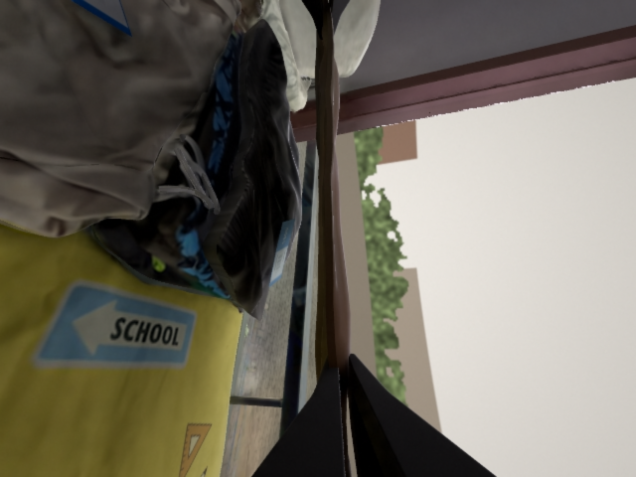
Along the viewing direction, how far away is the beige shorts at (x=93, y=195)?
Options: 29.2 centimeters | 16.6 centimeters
16.6 centimeters
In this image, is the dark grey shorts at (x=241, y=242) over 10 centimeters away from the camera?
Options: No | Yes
Yes
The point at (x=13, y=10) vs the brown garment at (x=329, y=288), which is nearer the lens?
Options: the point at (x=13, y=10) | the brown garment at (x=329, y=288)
the brown garment at (x=329, y=288)
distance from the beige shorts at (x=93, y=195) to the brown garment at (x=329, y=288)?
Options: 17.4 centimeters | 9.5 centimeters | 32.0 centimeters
17.4 centimeters
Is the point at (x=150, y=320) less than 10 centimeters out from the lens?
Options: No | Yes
No
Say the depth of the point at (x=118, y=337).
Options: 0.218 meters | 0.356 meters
0.218 meters
